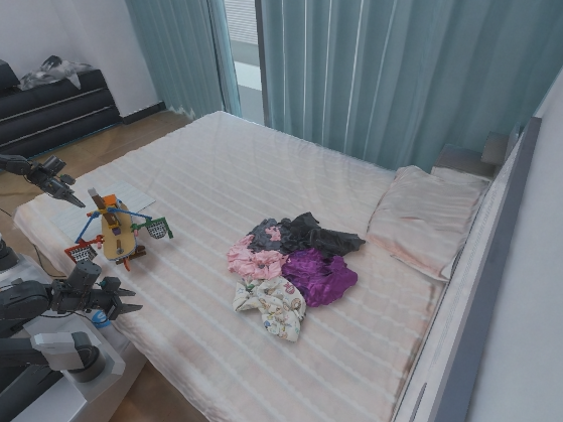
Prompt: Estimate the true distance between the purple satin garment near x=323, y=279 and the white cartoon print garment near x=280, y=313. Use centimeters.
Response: 20.2 centimeters

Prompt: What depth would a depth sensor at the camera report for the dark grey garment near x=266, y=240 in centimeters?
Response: 123.6 centimeters

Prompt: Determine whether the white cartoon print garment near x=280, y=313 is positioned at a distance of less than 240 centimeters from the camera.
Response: Yes

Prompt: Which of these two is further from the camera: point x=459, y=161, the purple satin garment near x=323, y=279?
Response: Point x=459, y=161

